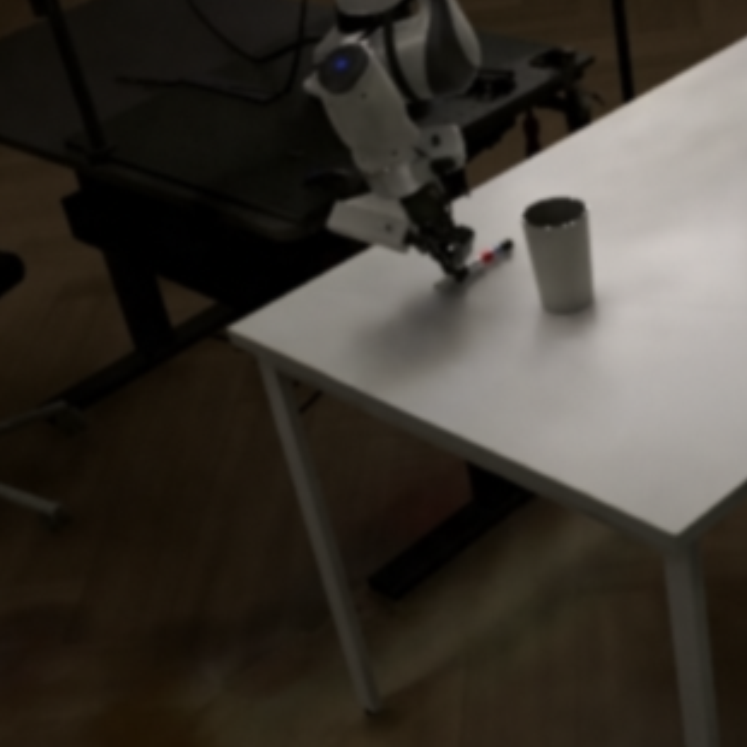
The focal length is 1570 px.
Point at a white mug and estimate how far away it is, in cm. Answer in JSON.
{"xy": [557, 249], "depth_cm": 194.0}
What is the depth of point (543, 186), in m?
2.310
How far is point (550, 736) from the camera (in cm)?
244.8
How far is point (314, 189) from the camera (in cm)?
227.9
